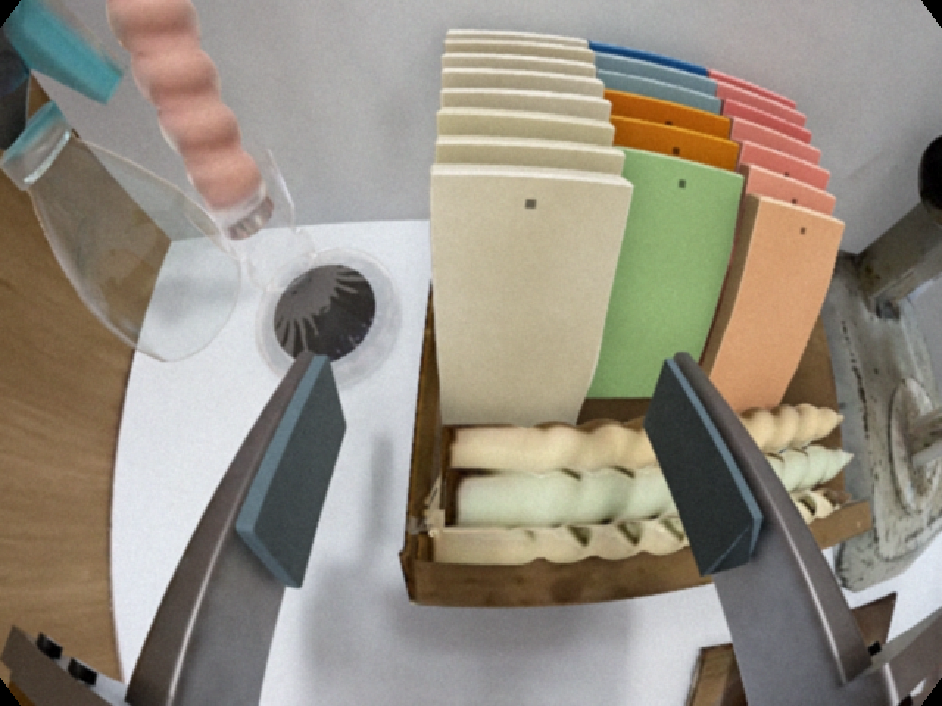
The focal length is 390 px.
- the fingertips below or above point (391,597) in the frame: above
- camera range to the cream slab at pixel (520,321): 112 millimetres
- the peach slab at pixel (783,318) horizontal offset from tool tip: right 113 millimetres
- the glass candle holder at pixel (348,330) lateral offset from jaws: left 60 millimetres
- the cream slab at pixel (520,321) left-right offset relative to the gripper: right 8 millimetres
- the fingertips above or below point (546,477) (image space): above
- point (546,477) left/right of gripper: right
